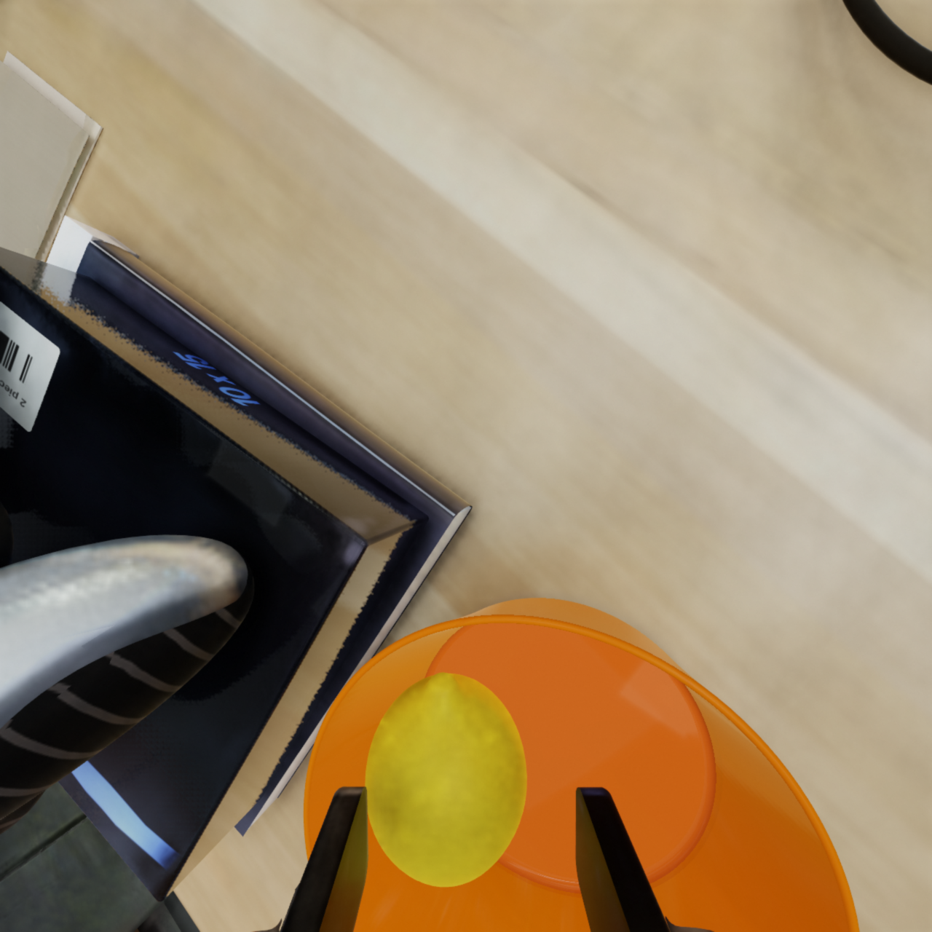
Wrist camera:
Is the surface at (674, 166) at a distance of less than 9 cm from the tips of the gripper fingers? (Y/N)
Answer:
N
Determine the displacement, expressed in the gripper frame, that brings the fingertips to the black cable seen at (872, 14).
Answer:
9.5 cm to the right, 18.9 cm up, 0.9 cm forward
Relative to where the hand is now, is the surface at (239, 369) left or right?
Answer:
left
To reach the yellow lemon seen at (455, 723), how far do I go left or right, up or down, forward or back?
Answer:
0.4 cm to the left, 1.7 cm up, 0.8 cm forward
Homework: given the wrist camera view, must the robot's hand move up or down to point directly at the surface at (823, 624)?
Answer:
up
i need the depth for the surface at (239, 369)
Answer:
approx. 15.0 cm
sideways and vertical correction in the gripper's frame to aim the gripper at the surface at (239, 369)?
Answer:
8.3 cm to the left, 11.4 cm up
